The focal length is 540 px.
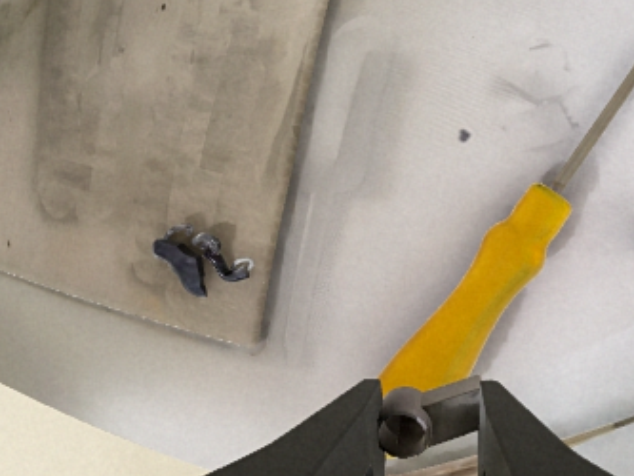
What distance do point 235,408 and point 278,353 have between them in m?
0.034

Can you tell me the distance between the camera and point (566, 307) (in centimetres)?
18.2

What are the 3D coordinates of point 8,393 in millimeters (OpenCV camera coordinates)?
(-830, 373, 1233)

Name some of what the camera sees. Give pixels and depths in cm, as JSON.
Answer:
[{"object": "large yellow screwdriver", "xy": [499, 267], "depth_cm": 16.6}, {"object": "flat rectangular mat", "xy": [143, 8], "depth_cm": 19.8}]

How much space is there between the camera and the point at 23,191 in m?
0.224

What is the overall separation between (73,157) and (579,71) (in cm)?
20.2

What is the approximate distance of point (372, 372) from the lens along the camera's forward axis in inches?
8.03

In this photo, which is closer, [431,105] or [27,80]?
[431,105]

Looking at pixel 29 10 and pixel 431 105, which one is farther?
pixel 29 10

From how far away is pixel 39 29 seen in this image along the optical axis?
0.212 m

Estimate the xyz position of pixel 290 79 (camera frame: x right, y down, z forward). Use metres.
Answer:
(-0.011, -0.056, 0.188)

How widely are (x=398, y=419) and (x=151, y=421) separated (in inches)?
7.23

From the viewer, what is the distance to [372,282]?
198mm

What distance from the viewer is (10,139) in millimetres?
223

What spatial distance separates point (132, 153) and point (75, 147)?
3.0cm

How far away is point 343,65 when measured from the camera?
0.622 feet

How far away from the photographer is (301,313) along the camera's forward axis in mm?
207
